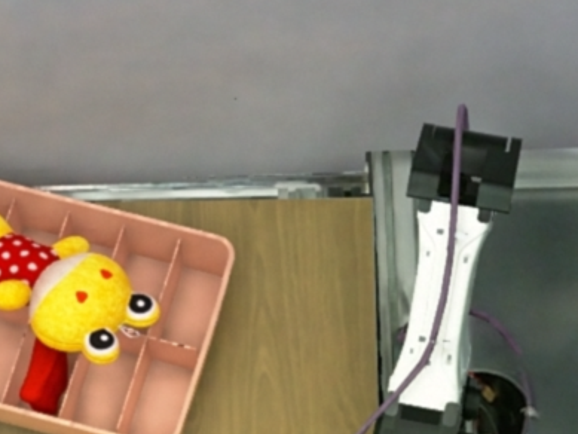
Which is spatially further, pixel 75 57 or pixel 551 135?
pixel 551 135

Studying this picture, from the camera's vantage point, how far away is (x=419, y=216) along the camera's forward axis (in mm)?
1936

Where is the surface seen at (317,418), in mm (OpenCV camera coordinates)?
(29, 205, 2285)

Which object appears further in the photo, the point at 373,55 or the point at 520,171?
the point at 520,171

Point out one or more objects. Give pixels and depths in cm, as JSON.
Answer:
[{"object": "yellow stuffed toy", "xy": [73, 314], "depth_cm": 217.5}]

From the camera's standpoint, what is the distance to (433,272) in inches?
76.17

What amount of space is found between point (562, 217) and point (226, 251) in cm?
36.9

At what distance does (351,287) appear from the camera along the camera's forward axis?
2.348m

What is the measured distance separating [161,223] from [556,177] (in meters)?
0.436

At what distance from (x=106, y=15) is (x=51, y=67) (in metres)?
0.115

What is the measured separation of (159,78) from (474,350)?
0.430 meters

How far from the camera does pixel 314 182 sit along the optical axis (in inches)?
96.85

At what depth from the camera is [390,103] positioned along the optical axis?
7.588ft

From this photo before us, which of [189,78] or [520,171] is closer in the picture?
[189,78]

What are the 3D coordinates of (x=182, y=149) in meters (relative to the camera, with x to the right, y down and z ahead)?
(-0.114, -0.072, 2.392)

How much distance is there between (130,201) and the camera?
7.858ft

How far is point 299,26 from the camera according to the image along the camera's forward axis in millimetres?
2166

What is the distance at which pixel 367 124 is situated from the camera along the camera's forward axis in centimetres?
235.3
